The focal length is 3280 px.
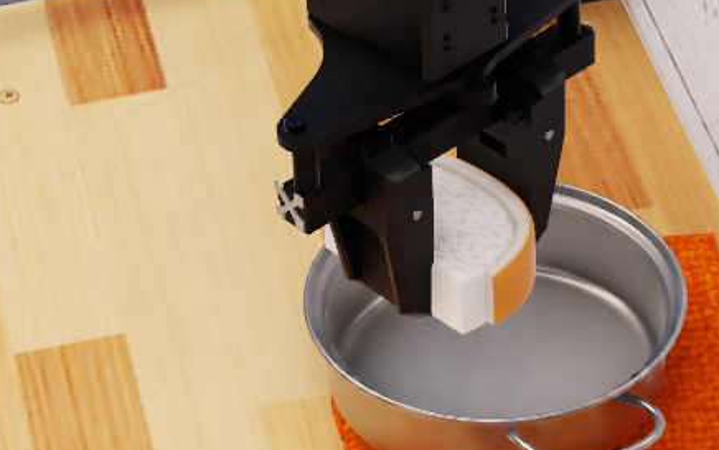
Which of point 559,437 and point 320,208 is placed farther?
point 559,437

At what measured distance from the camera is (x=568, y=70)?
84.6 centimetres

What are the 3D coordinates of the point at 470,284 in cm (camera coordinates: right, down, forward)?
(2.8, 1.5, 82.4)

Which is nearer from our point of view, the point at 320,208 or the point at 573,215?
the point at 320,208

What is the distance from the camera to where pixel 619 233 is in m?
0.925

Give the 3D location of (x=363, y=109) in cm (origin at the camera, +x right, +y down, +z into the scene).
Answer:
(0.1, -2.8, 79.4)

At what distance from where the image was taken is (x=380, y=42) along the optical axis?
805 millimetres

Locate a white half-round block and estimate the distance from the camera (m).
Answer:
(469, 243), 0.832 m

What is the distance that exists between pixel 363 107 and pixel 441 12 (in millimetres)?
30

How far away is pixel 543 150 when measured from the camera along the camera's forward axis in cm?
83.7

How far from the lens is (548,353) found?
922 mm

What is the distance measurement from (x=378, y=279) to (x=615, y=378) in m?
0.101

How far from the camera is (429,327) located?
932mm

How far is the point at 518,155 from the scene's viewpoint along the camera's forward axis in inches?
33.04

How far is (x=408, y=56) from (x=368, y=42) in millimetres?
15

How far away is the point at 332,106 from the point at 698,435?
0.543 ft

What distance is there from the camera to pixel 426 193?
811mm
